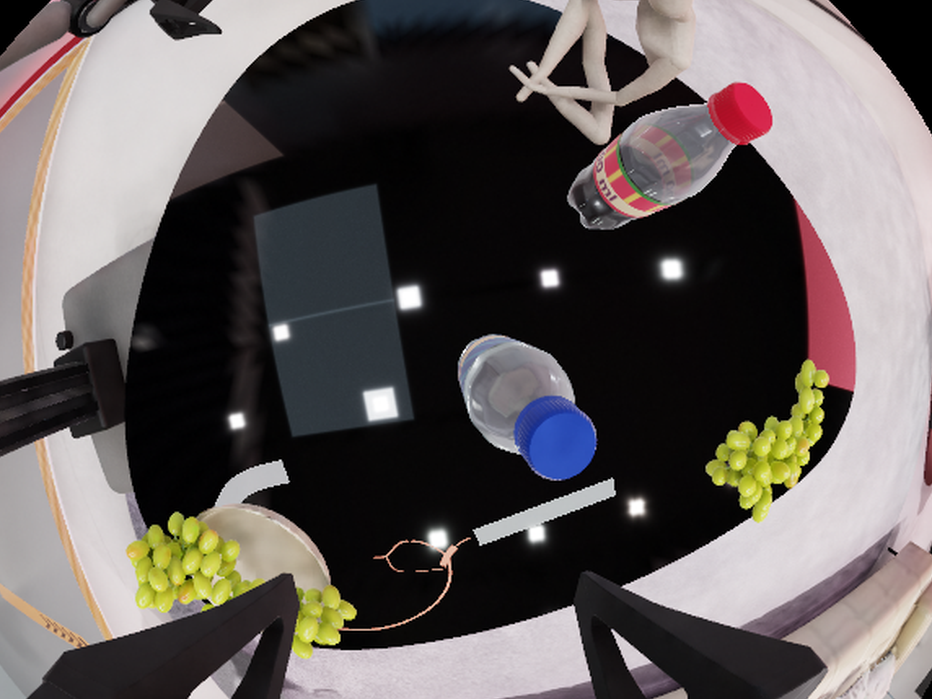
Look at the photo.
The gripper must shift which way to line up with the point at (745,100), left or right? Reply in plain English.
From what I can see, right.
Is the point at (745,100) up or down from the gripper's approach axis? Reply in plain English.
In gripper coordinates, the vertical direction toward the point at (745,100) is up.
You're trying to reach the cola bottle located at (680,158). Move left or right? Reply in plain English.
Right, no doubt.
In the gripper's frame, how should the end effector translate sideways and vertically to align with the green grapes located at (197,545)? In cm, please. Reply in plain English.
It's 26.4cm left and 15.5cm down in the gripper's frame.
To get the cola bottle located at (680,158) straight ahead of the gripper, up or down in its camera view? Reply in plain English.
That's a move up.
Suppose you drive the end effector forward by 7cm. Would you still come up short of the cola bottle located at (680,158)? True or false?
true
